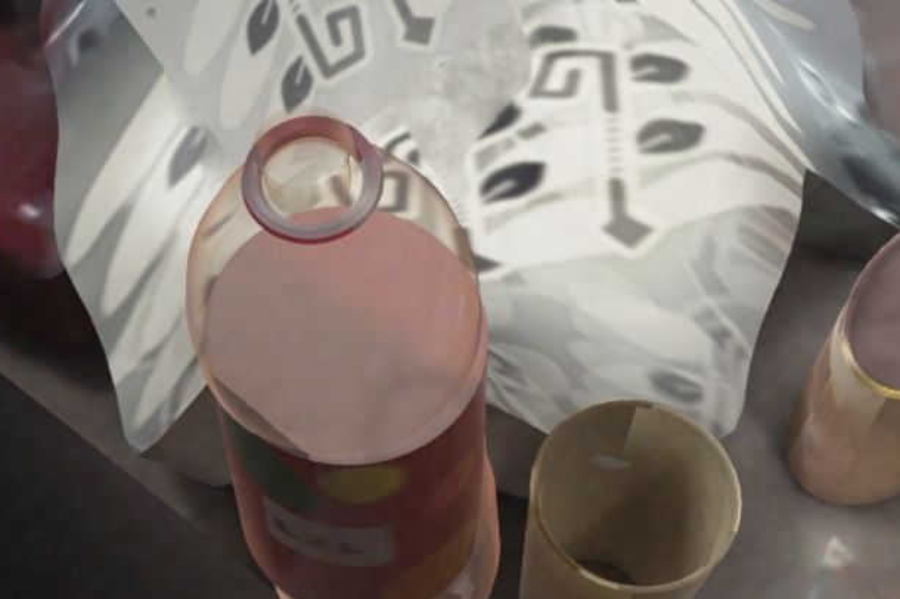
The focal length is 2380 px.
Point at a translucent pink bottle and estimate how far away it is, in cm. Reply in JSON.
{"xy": [351, 335], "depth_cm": 63.3}
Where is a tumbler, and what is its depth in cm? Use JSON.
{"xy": [630, 567], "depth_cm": 87.4}
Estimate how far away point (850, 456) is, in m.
0.870
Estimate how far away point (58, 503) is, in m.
1.015
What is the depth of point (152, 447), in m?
0.804
